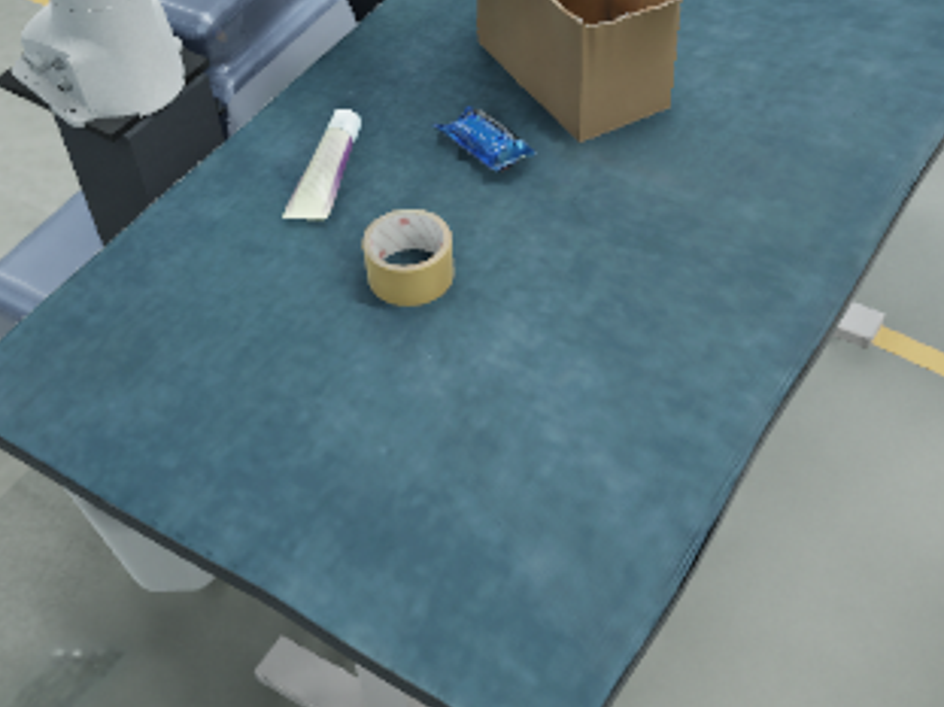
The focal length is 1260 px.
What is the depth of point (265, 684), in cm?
184.6
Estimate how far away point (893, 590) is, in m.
1.901
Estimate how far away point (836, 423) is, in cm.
210.1
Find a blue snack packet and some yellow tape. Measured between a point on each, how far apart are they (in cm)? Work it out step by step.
Blue snack packet: pixel (502, 147), depth ≈ 139.6 cm
Yellow tape: pixel (420, 235), depth ≈ 133.2 cm
Offset across the image ≈ 13.8 cm
Depth offset = 139.6 − 133.2 = 6.4 cm
Distance = √(offset across the image² + depth offset²) = √(13.8² + 6.4²) = 15.2 cm
